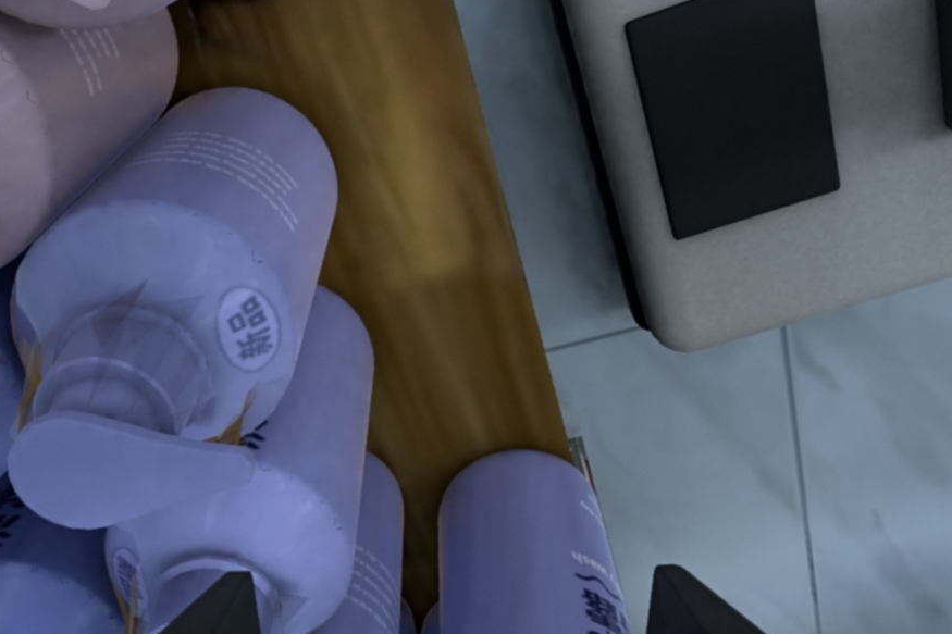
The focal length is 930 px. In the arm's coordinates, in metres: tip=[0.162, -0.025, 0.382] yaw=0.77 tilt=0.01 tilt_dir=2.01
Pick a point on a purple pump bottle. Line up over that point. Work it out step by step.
Purple pump bottle: pixel (180, 320)
Where the gripper would land: (435, 86)
Gap right in the image: about -0.065 m
Gap up in the image: about -0.018 m
Image right, in the arm's axes = (cos(yaw), sin(yaw)) = (cos(0.77), sin(0.77)) = (0.718, 0.696)
Image up, in the arm's axes = (-sin(yaw), cos(yaw)) = (-0.696, 0.718)
Move = gap right * image right + gap up * image up = -0.065 * (0.718, 0.696) + (-0.018) * (-0.696, 0.718) = (-0.034, -0.058) m
Target = tip + move = (0.162, -0.025) + (-0.034, -0.058) = (0.128, -0.083) m
Distance to move = sqrt((-0.034)^2 + (-0.058)^2) = 0.067 m
Already lined up (within 0.02 m)? 0.067 >= 0.02, so no
